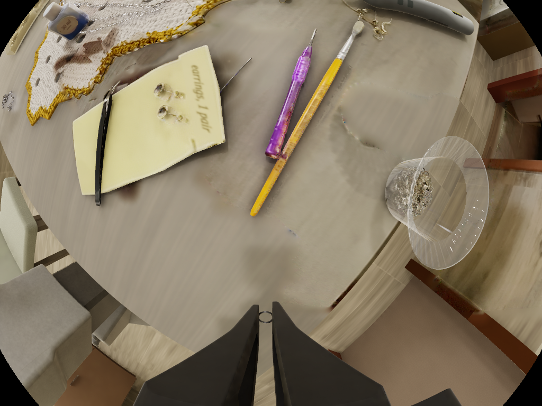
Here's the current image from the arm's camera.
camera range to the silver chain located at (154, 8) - 13 cm
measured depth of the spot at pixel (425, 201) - 15 cm
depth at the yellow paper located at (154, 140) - 16 cm
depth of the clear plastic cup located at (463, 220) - 13 cm
